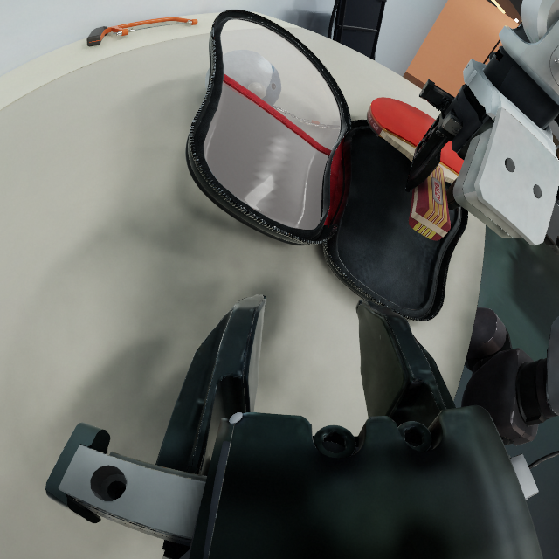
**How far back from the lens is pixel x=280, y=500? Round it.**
2 cm

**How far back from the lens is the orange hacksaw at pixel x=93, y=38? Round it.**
28 cm

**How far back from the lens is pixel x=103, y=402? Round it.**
12 cm

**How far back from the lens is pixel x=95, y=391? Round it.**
12 cm

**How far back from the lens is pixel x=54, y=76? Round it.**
24 cm

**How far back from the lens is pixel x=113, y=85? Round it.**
24 cm

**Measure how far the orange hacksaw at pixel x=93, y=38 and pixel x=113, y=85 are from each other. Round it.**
23 cm

